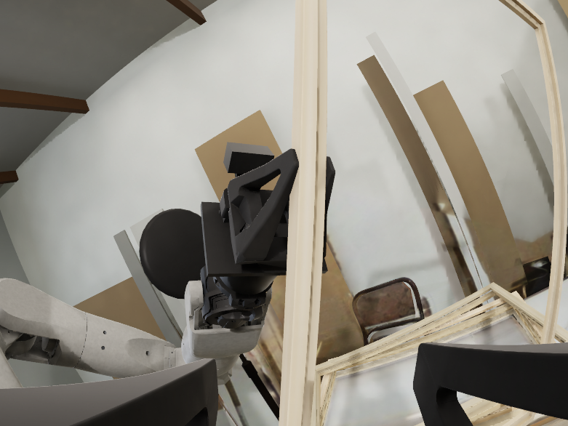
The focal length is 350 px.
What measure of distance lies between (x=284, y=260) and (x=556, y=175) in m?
0.397

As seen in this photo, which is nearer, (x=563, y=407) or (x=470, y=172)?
(x=563, y=407)

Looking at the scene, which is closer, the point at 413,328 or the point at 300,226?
the point at 300,226

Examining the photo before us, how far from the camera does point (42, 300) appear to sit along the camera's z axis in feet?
1.652

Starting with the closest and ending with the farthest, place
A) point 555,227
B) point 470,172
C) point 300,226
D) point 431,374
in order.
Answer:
point 431,374, point 300,226, point 555,227, point 470,172

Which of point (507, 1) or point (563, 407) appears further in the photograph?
point (507, 1)

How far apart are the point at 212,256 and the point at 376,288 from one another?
174.8 centimetres

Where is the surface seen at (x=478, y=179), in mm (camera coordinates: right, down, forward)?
(1034, -176, 1664)

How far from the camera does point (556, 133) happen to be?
374 mm

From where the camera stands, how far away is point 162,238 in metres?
1.546

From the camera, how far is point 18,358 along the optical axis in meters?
0.457

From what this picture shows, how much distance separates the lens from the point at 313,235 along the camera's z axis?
8.69 inches

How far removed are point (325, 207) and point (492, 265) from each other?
1877 millimetres

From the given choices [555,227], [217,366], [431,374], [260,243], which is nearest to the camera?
[431,374]

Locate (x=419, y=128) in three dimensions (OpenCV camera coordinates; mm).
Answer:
(708, -440, 1708)

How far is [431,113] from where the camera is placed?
5.577ft

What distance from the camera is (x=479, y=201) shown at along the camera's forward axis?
1681 millimetres

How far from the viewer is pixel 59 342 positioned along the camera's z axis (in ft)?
1.593

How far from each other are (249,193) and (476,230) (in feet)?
5.924

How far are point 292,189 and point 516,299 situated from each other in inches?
32.95

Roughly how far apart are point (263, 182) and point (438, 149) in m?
1.683

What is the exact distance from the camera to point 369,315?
189.3 cm

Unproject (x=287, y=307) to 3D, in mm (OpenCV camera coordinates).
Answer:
(2, 60, 218)
